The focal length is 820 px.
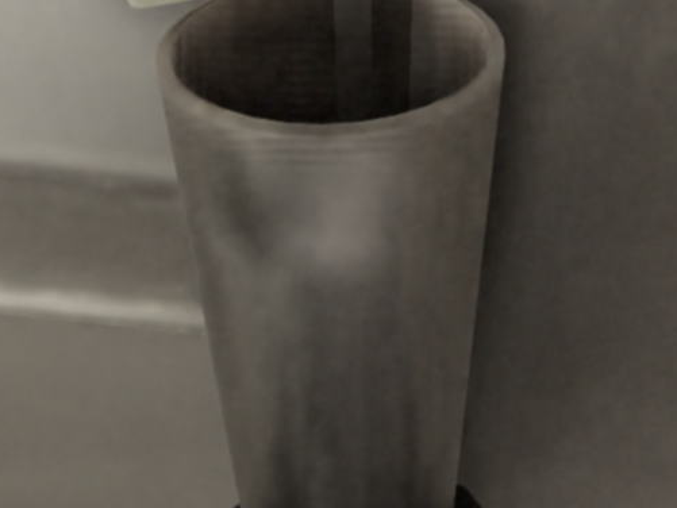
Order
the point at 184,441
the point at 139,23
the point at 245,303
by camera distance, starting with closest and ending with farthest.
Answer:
1. the point at 245,303
2. the point at 139,23
3. the point at 184,441

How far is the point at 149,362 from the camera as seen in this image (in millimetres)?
201

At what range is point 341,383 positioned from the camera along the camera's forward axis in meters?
0.064

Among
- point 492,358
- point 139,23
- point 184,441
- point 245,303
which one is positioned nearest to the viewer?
point 245,303

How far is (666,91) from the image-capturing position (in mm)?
72

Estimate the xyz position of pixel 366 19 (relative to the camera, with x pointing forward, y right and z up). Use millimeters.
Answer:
(68, 2, 20)

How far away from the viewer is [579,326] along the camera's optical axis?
92mm

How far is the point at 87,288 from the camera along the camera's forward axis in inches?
5.73

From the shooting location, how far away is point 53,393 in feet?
0.687

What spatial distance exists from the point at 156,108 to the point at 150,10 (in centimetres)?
1.9

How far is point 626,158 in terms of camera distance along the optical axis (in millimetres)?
77

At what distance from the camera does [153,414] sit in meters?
0.215

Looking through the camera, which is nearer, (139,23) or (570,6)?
(570,6)

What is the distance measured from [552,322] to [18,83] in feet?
0.346

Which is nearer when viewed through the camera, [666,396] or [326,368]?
[326,368]

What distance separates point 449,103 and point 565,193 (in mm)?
33

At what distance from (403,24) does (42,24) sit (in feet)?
0.305

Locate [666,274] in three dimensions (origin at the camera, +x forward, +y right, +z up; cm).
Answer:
(8.7, 3.5, -0.2)

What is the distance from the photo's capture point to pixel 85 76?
0.145 meters

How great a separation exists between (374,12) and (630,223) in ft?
0.113

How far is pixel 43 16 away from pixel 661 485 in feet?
0.397

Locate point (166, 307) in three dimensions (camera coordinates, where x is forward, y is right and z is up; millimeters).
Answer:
(146, -31, -10)

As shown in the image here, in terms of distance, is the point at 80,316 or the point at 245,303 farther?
the point at 80,316
